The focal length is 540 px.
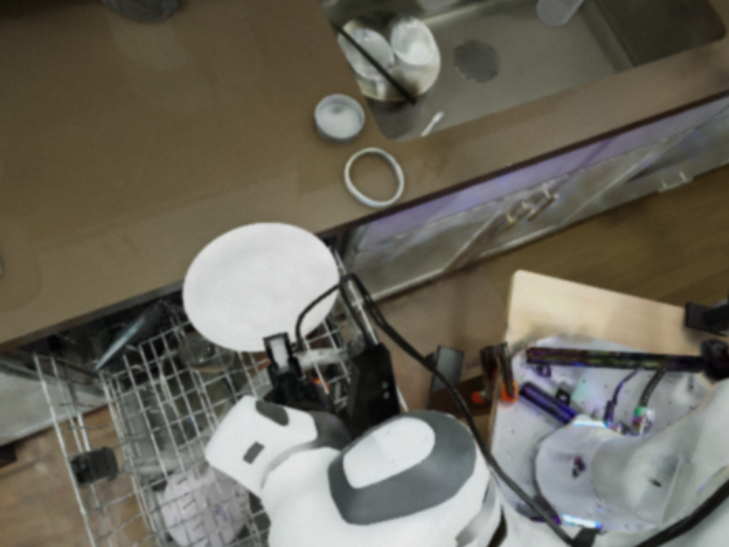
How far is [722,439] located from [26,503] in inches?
63.21

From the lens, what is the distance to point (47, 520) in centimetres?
142.8

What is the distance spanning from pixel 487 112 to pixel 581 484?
2.490 feet

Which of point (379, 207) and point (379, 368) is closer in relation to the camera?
point (379, 368)

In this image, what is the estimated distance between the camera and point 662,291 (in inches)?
75.27

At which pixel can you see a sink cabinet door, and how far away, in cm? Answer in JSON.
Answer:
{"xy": [565, 201], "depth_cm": 144.9}

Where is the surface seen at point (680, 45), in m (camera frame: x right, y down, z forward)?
(0.652, -0.471, 1.153)

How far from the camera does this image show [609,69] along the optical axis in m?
1.27

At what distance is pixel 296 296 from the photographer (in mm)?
698

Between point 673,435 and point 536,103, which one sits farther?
point 536,103

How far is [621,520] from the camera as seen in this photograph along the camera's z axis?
0.81 metres

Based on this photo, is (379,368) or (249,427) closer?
(249,427)

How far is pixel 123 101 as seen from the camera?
2.702ft

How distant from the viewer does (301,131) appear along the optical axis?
0.85 metres

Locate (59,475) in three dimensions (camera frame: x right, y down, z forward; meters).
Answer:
(-0.840, 0.555, 1.464)

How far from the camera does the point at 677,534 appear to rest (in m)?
0.32

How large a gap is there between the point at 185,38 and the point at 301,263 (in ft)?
1.45

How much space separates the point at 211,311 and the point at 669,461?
0.59 meters
